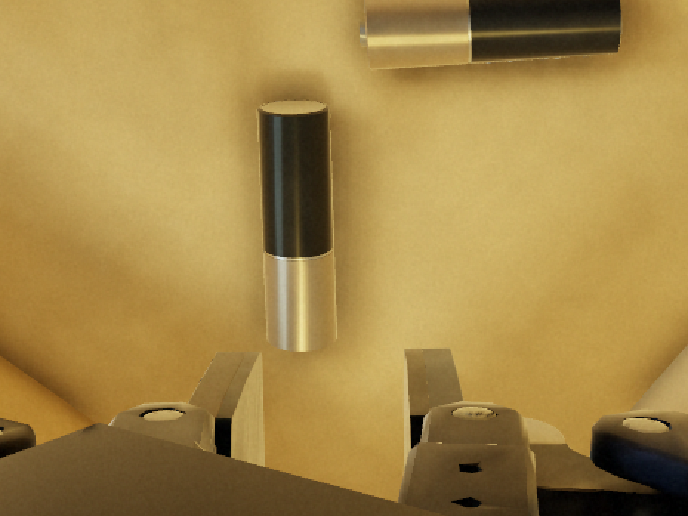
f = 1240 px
I want to know how far the large battery at (289, 253) is from the camera.
9.6 inches.
Estimate how far from the lens the spot at (685, 48) is.
9.7 inches.
What depth would a depth sensor at the camera report for the spot at (274, 331)?
9.9 inches.
Judge whether the spot at (383, 238) lies more than 5 inches away from the camera. (Y/N)
Y.
Depth to the spot at (499, 120), please.
9.9 inches.
dist the spot at (138, 113) to the large battery at (289, 253)?
1.7 inches.
